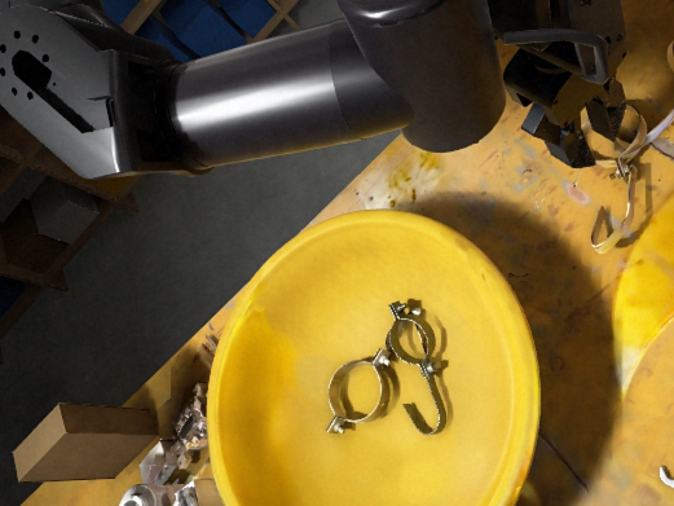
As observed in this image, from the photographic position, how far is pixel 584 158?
0.529 meters

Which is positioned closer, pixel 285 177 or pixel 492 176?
pixel 492 176

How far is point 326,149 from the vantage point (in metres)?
2.108

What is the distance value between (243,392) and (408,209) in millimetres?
312

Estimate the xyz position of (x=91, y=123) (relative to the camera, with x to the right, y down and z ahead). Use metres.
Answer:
(-0.160, -0.084, 0.372)

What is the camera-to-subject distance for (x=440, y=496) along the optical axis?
0.569 m

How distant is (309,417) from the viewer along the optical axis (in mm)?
692

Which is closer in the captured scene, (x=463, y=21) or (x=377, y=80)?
(x=463, y=21)

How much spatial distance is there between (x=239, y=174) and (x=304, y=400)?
1.748m

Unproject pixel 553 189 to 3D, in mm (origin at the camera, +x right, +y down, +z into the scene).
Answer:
(249, -73, 630)

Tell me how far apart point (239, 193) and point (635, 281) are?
189.9cm

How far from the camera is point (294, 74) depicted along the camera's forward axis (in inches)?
13.49

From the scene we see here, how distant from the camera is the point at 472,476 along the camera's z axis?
1.806 feet

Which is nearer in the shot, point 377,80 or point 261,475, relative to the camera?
point 377,80

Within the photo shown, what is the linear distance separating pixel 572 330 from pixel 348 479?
0.303m

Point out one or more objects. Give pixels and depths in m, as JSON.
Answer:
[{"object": "metal pipe clamp", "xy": [608, 163], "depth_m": 0.585}]

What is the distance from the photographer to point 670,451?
49.6 centimetres

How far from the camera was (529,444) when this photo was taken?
455 mm
